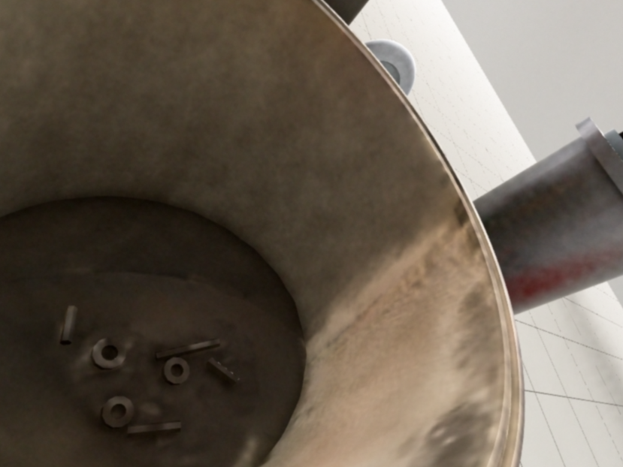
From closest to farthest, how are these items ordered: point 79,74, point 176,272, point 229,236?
point 79,74 < point 176,272 < point 229,236

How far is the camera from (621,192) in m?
0.383

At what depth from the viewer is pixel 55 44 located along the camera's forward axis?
137mm

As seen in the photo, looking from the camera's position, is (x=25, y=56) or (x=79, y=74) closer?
(x=25, y=56)

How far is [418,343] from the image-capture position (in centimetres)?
14.6

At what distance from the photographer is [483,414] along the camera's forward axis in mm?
101

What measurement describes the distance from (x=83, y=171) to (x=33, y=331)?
8.8cm

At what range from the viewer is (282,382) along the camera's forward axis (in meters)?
0.184

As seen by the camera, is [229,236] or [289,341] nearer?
[289,341]

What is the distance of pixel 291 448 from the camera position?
0.491ft

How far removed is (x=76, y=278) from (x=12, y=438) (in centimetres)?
7.4

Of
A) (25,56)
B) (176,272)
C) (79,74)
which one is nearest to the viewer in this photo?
(25,56)

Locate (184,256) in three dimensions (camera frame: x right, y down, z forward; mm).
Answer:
(-73, 13, 217)

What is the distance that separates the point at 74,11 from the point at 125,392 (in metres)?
0.144

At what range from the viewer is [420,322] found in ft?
0.497

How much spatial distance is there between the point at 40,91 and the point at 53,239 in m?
0.079

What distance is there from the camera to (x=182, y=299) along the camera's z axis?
0.197m

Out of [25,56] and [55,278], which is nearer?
[25,56]

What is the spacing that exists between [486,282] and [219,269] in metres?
0.140

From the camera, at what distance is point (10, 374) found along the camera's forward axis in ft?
0.473

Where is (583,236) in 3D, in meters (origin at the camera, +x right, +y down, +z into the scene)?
(0.274, 0.004, 0.406)

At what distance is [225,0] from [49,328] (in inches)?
6.13

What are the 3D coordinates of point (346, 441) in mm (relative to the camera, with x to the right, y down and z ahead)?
(12, 71, 130)
